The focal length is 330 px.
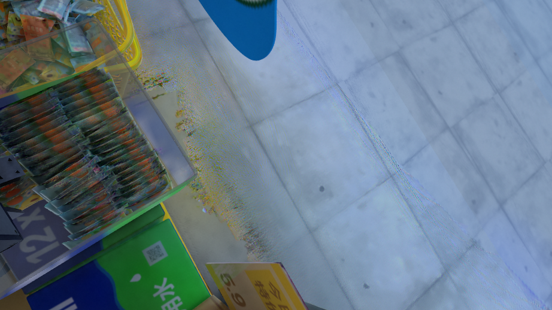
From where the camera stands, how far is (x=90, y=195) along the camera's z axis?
47.5 cm

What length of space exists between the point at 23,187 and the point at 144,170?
0.16 metres

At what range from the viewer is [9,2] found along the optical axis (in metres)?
0.66

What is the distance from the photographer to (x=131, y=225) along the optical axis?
52.1 cm

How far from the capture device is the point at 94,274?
48.9cm

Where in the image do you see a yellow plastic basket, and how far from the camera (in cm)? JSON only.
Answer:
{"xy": [121, 2], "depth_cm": 56.3}

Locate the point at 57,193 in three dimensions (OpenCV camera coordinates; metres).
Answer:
(-0.314, 0.055, 0.464)

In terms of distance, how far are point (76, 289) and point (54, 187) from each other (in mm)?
155

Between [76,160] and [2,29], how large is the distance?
16.36 inches

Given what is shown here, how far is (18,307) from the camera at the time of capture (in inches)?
45.02

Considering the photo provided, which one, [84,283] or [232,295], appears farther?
[84,283]

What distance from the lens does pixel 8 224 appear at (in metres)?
0.33

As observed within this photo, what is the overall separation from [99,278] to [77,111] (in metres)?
0.25

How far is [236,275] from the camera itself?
387 mm

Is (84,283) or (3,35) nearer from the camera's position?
(84,283)

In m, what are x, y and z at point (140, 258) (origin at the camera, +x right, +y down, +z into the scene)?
(-0.214, 0.164, 0.516)

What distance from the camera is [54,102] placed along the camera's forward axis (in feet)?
1.59

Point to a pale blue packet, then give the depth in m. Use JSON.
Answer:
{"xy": [58, 3], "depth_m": 0.666}

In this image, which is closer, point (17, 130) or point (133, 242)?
point (17, 130)
